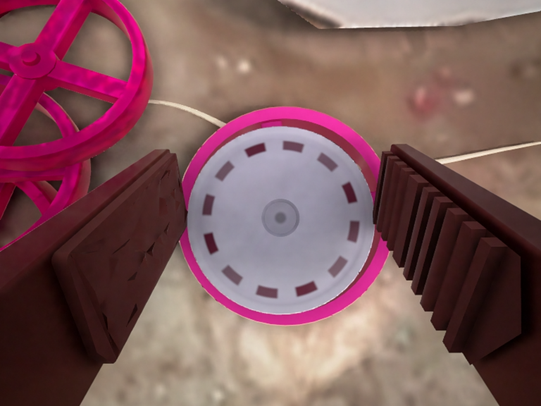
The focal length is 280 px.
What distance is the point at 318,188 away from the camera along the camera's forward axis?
7.7 cm

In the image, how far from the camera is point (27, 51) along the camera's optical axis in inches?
3.22

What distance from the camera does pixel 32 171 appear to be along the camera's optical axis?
0.273 feet

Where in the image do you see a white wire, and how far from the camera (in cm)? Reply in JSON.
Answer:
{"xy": [458, 158], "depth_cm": 8.9}

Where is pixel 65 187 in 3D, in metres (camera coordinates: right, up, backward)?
(-0.059, 0.004, -0.082)

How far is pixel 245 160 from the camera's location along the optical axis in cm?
8.0

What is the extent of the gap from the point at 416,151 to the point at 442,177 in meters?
0.016

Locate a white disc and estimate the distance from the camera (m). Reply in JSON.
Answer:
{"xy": [303, 193], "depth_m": 0.075}

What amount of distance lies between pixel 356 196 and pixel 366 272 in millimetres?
22

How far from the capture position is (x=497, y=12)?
0.289 ft

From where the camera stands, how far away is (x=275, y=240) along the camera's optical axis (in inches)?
2.92

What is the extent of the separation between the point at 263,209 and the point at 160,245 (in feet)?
0.088

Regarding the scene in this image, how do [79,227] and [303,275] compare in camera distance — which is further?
[303,275]

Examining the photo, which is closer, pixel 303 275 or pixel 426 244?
pixel 426 244

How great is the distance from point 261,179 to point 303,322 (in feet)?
0.139

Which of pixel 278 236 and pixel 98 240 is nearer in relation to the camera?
pixel 98 240

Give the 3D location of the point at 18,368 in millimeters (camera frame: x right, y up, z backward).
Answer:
(-27, -18, -30)

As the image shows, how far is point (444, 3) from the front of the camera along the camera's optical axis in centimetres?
8.9

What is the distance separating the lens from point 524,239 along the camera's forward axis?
34 mm

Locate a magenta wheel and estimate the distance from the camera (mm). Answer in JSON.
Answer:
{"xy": [129, 105], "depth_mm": 82}
